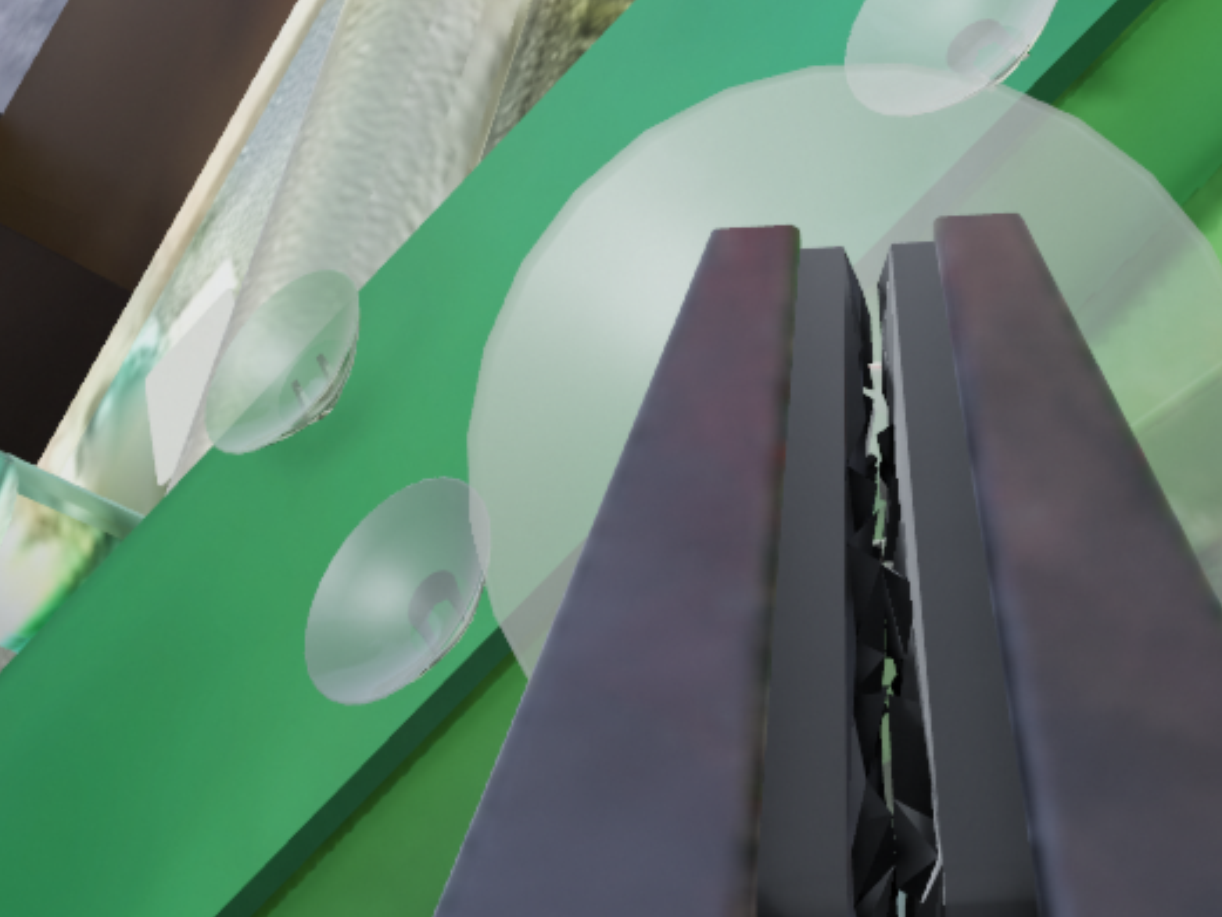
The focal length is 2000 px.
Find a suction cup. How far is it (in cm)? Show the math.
Pixel: (294, 374)
Edges: (243, 452), (334, 270)
Size in pixels = √((334 - 243)² + (452 - 270)²) = 203 px
Physical size ≈ 4.2 cm
Depth = focal length × physical size / size in pixels = 2000 × 4.2 / 203 = 41.4 cm
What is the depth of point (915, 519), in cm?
6.1
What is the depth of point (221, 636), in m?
0.383
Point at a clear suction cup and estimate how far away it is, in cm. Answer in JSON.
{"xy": [404, 620], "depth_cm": 34.8}
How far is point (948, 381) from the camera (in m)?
0.072
